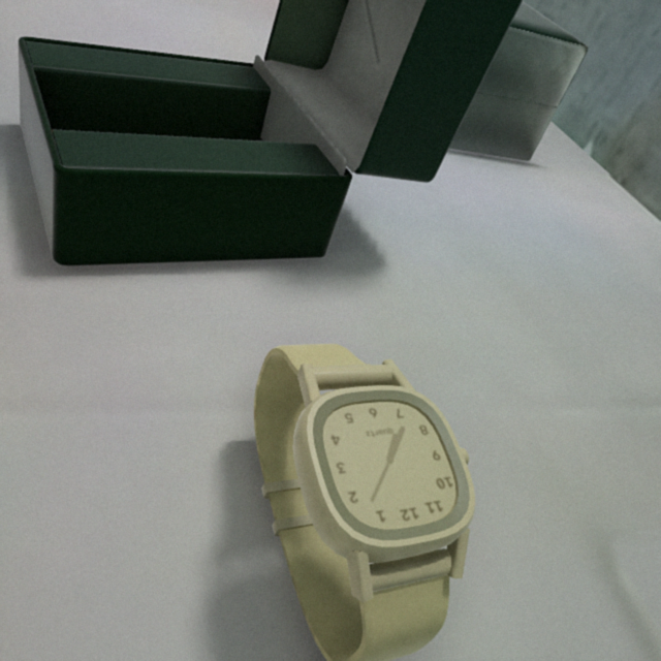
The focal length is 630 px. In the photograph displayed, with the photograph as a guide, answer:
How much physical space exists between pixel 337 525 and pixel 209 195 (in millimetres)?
138

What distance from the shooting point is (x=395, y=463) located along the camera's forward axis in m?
0.12

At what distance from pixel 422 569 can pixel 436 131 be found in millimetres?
170

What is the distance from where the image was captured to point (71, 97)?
24.7 centimetres

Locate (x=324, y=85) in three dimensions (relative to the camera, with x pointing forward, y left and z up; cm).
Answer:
(29.7, 0.3, 11.5)

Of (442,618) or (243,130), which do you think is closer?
(442,618)

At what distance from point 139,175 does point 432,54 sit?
10.5 cm

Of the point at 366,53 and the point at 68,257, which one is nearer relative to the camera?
the point at 68,257

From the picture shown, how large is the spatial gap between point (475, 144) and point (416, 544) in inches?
13.04

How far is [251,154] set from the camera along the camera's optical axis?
0.750 feet

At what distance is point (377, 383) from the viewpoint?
13.7 cm

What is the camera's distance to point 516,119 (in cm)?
39.1

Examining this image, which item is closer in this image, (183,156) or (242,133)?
(183,156)

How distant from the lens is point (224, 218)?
0.733ft

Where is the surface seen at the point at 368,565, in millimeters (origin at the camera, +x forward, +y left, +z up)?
(110, -7, -41)

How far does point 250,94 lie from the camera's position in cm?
27.7

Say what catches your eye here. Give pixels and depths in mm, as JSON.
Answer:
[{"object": "green watch box", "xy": [208, 191], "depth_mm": 213}, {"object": "cream watch", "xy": [398, 449], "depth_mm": 124}]

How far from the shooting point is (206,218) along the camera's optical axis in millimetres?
220
